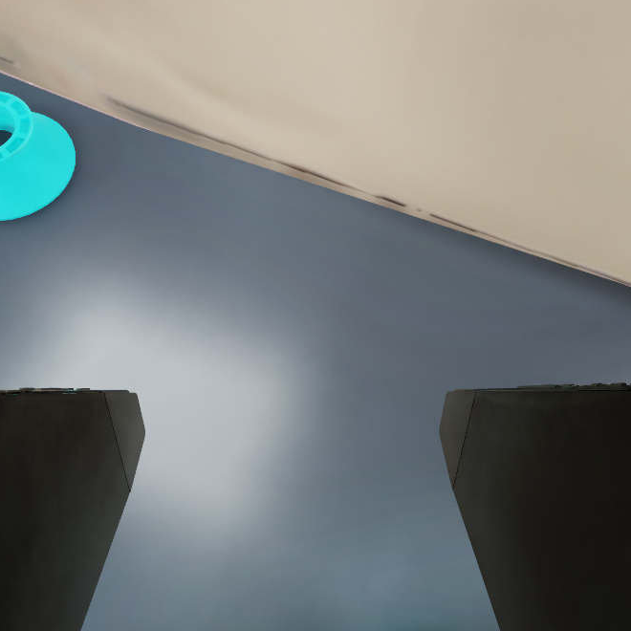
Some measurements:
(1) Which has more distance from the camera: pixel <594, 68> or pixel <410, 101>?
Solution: Pixel <410, 101>.
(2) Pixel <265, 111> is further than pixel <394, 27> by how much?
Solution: 61 millimetres.
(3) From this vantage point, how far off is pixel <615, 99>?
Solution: 197 millimetres.
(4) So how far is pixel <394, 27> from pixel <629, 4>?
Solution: 73 millimetres.
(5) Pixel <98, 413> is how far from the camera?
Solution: 93 millimetres.
